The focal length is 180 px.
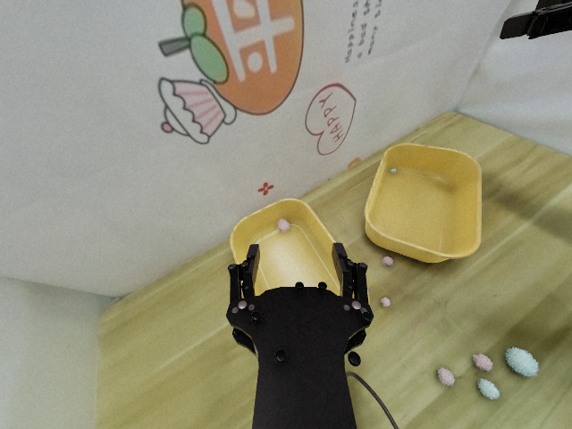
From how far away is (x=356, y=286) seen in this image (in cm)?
15.0

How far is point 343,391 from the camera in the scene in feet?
0.27

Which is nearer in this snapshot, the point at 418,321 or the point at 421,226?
the point at 418,321

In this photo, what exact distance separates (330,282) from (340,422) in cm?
26.9

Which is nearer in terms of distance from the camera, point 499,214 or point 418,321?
point 418,321

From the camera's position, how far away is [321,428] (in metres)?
0.07

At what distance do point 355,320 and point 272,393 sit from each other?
57mm

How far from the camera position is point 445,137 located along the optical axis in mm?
488

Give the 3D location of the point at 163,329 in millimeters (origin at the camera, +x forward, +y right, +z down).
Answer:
(340, -226, 212)

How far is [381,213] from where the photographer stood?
39.4cm

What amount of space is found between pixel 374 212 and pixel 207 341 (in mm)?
403

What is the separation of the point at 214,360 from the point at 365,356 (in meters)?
0.24

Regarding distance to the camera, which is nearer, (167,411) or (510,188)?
(167,411)

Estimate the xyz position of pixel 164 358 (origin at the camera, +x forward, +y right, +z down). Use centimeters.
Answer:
(31.3, -20.6, 24.5)

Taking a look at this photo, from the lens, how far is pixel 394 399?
9.65 inches

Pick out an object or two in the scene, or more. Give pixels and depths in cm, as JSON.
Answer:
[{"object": "small light blue pom pom", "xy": [490, 390], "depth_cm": 22.6}, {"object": "yellow bin", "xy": [407, 223], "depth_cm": 37.2}, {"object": "large light blue pom pom", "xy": [518, 356], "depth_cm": 23.4}]

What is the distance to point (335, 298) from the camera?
0.12m

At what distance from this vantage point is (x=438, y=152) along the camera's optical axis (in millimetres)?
388
